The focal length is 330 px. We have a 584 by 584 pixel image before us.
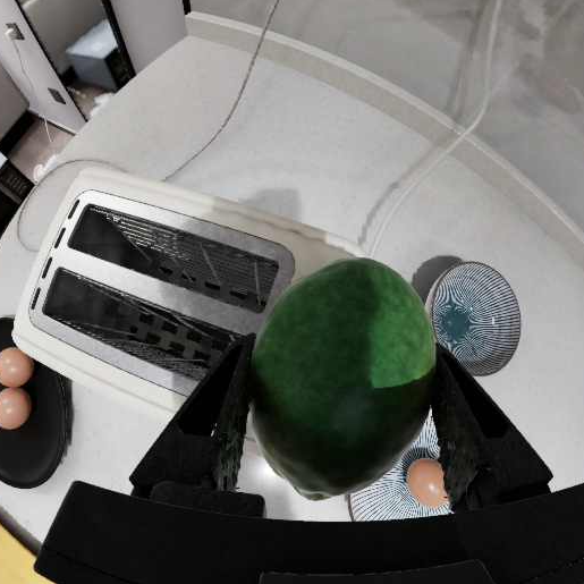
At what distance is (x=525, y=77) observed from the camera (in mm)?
236

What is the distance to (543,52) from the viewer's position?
196mm

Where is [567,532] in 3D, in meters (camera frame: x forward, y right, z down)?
(0.027, 0.042, 0.036)

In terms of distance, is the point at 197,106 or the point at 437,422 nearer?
the point at 437,422

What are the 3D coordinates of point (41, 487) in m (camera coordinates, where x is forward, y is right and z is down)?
(0.257, -0.304, 0.222)

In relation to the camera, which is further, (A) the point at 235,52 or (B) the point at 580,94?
(A) the point at 235,52

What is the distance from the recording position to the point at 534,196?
0.347 m

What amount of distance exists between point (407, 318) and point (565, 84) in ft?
1.184

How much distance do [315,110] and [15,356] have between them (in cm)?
45.8

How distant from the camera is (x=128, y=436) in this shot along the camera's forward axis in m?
0.285

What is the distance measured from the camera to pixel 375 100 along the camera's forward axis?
1.254 ft

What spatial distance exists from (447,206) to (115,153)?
1.401ft

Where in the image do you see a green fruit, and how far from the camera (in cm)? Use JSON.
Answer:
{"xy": [345, 341], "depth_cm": 8.1}

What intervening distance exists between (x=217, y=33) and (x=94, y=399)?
530 millimetres

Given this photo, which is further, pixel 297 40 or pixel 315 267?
pixel 297 40

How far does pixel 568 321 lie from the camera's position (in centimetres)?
35.2

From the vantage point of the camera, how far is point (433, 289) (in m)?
0.282

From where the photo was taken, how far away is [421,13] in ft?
0.804
